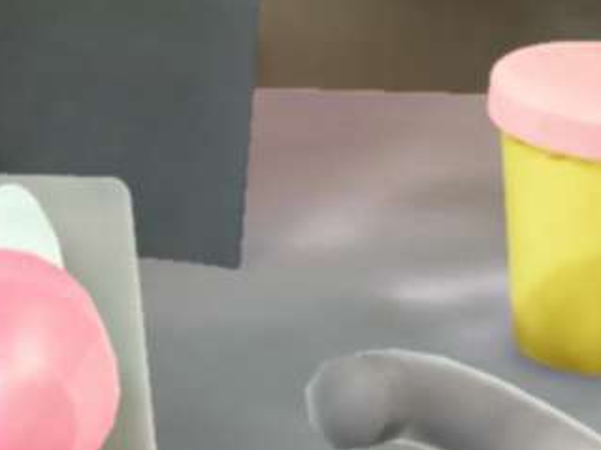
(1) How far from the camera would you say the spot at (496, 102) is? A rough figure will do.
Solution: 0.65 metres.
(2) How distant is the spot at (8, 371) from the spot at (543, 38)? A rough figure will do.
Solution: 0.50 metres.
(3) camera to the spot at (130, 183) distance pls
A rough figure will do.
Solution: 0.70 metres.
